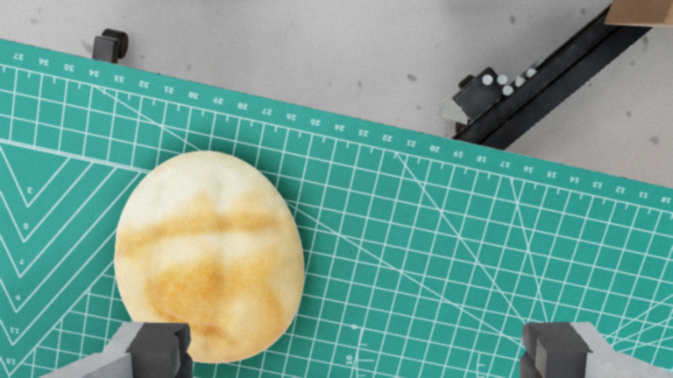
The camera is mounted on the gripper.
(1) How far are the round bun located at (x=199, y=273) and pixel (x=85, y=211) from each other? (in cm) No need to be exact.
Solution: Approximately 7 centimetres
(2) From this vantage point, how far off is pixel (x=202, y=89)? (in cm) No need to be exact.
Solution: Approximately 26 centimetres
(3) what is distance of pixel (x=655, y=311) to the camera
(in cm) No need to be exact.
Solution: Approximately 28 centimetres
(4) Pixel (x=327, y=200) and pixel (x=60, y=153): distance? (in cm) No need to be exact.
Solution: Approximately 11 centimetres
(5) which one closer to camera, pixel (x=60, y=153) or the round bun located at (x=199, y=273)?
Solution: The round bun located at (x=199, y=273)
